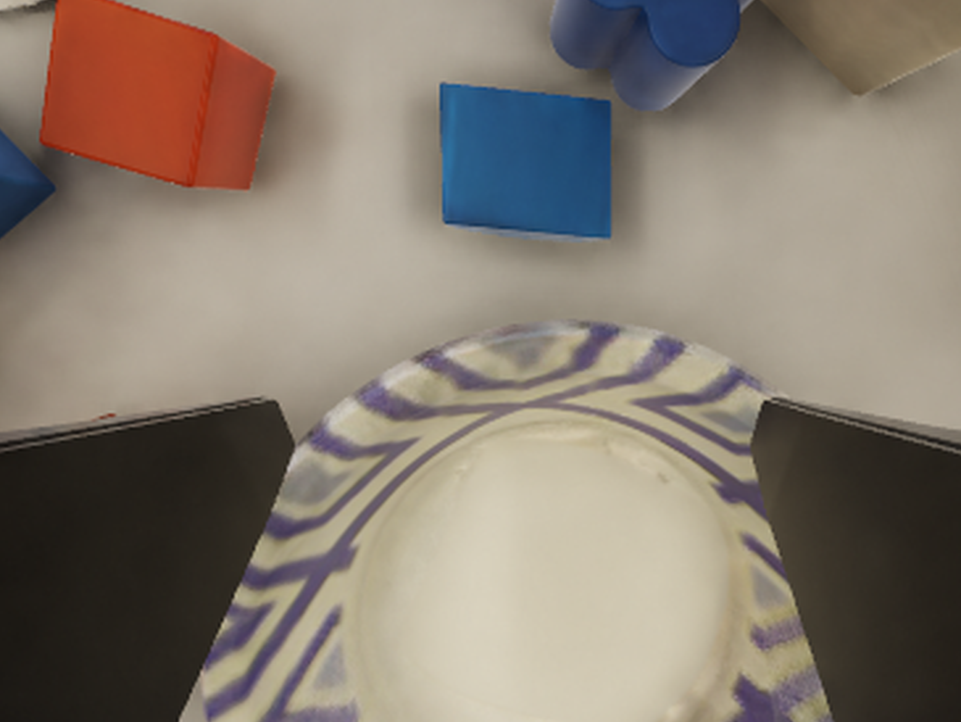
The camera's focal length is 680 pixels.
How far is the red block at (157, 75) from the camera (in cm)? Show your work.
Real size ≈ 2.9 cm
Endpoints: (130, 171), (174, 21)
Size in the image = √((174 - 130)² + (171 - 21)²) = 156 px
Distance = focal length · real size / size in the image = 680 · 2.9 / 156 = 12.6 cm
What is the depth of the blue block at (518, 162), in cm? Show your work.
Real size ≈ 3.7 cm
Endpoints: (442, 162), (610, 162)
Size in the image = 610 - 442 = 168 px
Distance = focal length · real size / size in the image = 680 · 3.7 / 168 = 15.0 cm
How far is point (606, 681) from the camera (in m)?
0.181
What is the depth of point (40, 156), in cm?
15.7
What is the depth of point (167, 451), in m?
0.076
